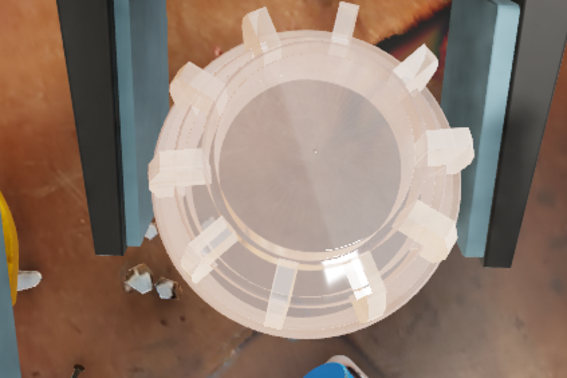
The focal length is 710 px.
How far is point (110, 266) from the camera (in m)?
0.240
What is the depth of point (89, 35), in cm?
9.4
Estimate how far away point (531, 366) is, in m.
0.239
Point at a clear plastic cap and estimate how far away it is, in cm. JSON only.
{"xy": [260, 225], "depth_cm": 7.2}
